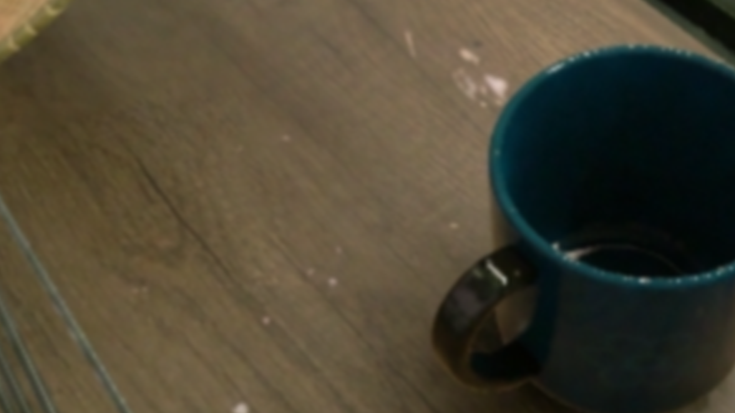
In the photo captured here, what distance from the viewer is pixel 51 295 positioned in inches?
12.60

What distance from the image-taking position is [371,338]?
44.1cm

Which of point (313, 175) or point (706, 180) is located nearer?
point (706, 180)

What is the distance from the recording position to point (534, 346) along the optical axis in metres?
0.401

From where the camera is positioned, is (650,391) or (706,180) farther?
(706,180)

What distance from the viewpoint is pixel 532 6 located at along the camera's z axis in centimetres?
53.7

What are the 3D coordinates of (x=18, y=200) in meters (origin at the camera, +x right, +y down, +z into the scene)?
(-0.130, -0.002, 0.487)

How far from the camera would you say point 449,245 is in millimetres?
463

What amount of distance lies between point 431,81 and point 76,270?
0.156 meters

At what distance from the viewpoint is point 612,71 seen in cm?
40.6

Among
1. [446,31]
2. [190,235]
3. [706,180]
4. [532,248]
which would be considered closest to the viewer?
[532,248]

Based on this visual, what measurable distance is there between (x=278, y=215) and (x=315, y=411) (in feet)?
0.274

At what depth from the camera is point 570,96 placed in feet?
1.339

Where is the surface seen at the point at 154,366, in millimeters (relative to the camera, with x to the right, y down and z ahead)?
(-72, 54, 439)

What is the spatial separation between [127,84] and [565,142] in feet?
0.625

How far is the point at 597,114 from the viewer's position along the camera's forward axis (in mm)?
419

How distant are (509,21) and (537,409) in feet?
0.593

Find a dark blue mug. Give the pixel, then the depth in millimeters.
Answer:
(620, 237), 454 millimeters
